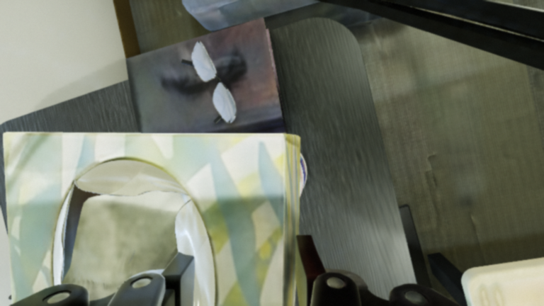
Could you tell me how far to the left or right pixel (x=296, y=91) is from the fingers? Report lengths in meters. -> 0.049 meters right
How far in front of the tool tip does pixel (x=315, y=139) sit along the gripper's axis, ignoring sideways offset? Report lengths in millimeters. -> around 297 millimeters
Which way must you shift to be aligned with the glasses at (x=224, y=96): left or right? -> left
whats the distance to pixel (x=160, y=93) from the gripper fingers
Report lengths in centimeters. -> around 36.1 centimeters
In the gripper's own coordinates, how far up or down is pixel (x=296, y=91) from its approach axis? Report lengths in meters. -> 0.136 meters up
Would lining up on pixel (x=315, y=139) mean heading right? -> yes
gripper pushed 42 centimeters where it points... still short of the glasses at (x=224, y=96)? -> no
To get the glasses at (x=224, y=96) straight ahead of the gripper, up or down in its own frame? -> up
